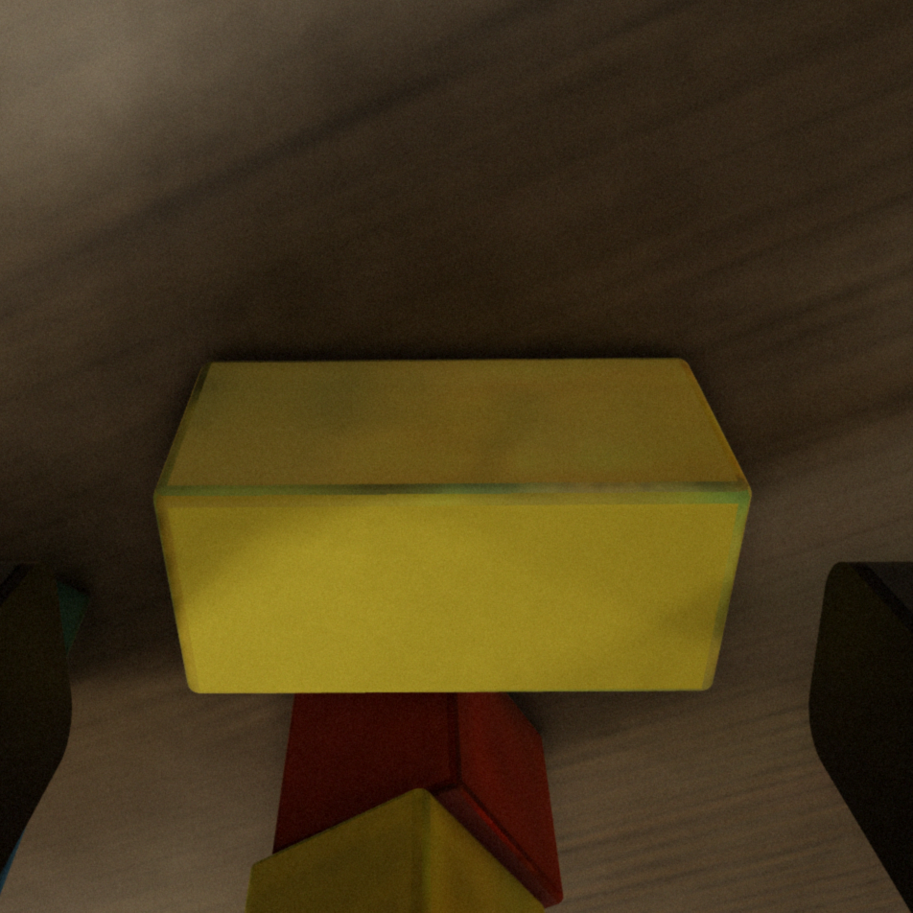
What move in the plane at right angles to the fingers makes the tool tip face the surface at (19, 424) head-on? left: 0.055 m, up: 0.012 m
Is the surface at (53, 548) or the surface at (794, 886) nearer my end effector? the surface at (53, 548)
How far forward until the jaws are level with the surface at (19, 424)? 0.032 m
